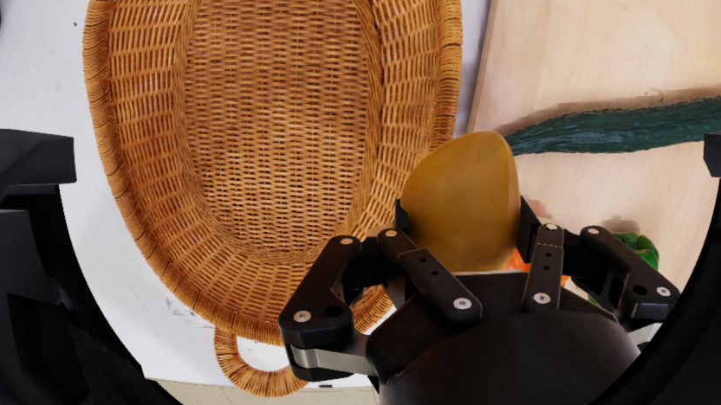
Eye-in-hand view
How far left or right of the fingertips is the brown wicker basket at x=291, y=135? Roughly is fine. left 12 centimeters
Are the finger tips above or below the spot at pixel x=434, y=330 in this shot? above
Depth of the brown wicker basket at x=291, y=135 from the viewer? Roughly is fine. 32 centimeters
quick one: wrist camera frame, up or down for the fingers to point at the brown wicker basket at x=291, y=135 up
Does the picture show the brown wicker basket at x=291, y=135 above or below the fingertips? above
